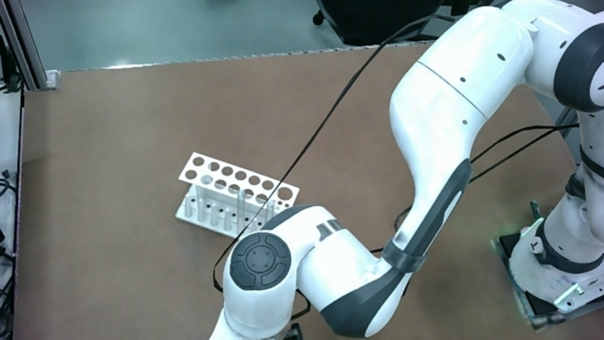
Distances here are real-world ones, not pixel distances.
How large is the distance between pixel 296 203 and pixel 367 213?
152 millimetres

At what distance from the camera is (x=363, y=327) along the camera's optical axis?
0.719 metres

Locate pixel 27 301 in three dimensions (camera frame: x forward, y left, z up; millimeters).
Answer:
(1125, 496, -237)

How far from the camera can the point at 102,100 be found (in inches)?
55.76

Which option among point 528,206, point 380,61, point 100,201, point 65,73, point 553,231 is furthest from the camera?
point 380,61

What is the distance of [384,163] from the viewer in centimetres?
138.5

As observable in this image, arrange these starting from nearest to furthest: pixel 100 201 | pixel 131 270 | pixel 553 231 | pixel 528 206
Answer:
pixel 553 231
pixel 131 270
pixel 100 201
pixel 528 206

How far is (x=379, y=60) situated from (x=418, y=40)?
108.7 cm

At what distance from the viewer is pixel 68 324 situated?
1.112 metres

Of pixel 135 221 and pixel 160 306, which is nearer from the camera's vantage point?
pixel 160 306

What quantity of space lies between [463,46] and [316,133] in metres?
0.222

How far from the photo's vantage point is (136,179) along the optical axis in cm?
130.2

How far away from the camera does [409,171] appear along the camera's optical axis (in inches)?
54.29

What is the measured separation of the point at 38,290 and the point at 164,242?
0.242m

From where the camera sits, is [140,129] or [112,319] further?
[140,129]

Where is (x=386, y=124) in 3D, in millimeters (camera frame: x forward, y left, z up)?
(1451, -197, 106)

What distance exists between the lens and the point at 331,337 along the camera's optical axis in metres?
1.143

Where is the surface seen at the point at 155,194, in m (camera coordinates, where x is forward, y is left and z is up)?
(1.285, 0.303, -0.050)

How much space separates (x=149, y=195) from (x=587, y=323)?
906mm

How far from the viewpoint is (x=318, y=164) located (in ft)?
4.483

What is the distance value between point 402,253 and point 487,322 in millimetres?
569

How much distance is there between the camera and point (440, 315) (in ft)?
3.895

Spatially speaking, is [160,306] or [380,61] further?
[380,61]
